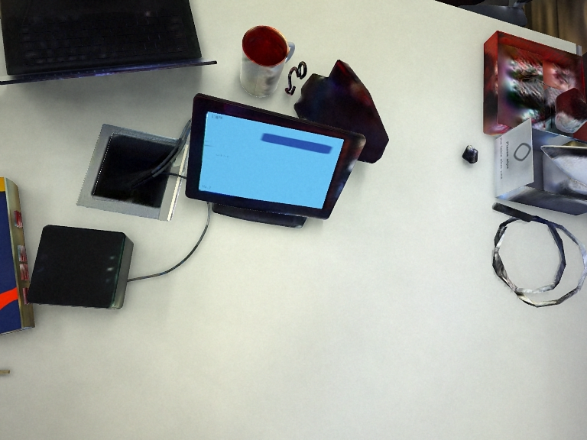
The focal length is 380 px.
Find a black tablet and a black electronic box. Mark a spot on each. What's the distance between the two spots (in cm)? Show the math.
Black tablet: pixel (310, 166), depth ≈ 61.7 cm
Black electronic box: pixel (92, 266), depth ≈ 57.1 cm
Gap across the image ≈ 37.1 cm
Depth gap = 61.7 - 57.1 = 4.6 cm
Distance = √(gap across the image² + depth gap²) = √(37.1² + 4.6²) = 37.4 cm
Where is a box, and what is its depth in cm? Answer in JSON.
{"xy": [524, 167], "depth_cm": 76.2}
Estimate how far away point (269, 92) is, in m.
0.765
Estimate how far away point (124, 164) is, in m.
0.685
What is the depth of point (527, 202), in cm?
83.6
